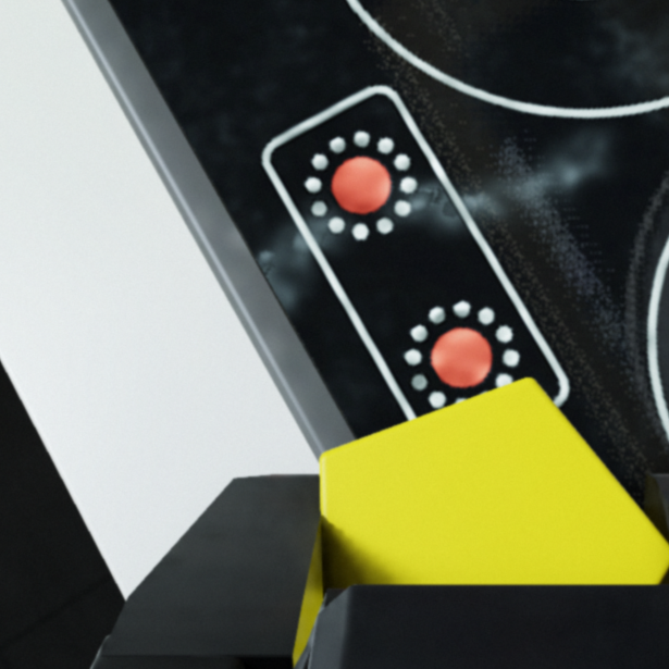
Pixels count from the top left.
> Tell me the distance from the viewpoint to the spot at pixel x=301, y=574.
10.3 cm.
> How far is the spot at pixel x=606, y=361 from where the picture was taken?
18.9 cm.
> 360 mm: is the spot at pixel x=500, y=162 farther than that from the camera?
No.
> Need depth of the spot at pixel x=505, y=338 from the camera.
19.1 cm.
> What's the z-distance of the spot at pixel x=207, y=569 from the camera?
10.5 cm.
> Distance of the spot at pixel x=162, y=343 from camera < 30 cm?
Yes.
